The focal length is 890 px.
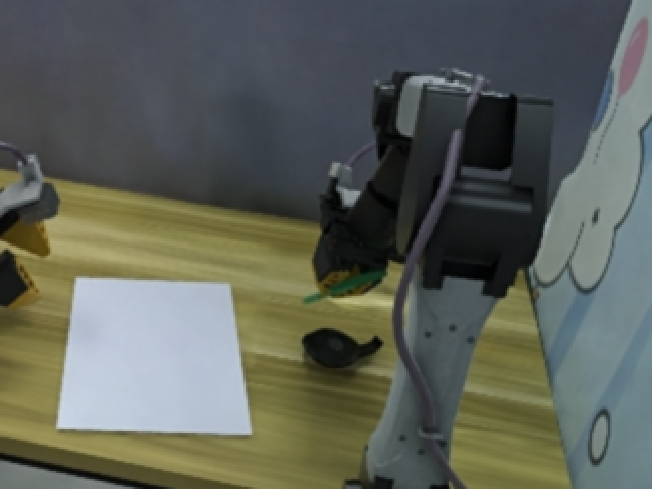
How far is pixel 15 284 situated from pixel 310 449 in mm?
375

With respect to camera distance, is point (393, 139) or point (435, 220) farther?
point (393, 139)

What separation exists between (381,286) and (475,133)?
62.1cm

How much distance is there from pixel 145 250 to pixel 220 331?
21.8cm

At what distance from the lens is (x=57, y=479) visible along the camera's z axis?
181.6cm

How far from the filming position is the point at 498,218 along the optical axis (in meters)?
0.639

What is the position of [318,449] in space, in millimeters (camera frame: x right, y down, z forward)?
(-7, 226, 973)

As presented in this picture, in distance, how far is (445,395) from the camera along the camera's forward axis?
694mm

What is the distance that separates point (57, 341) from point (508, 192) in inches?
24.85

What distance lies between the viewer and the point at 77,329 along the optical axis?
1.079 m

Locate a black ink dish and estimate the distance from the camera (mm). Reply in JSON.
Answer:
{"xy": [343, 349], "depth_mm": 1130}

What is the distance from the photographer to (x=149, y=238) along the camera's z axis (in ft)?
4.274

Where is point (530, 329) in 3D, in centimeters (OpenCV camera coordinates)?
(27.5, 11.7, 125.6)

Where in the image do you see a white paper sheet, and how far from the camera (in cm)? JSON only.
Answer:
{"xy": [180, 359], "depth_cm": 106.3}

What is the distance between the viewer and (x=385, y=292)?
4.189 ft

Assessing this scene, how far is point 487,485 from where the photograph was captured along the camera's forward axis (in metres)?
0.972

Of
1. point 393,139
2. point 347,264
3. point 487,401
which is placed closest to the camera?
point 393,139

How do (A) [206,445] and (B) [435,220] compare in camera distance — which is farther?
(A) [206,445]

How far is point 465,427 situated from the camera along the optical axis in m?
1.050
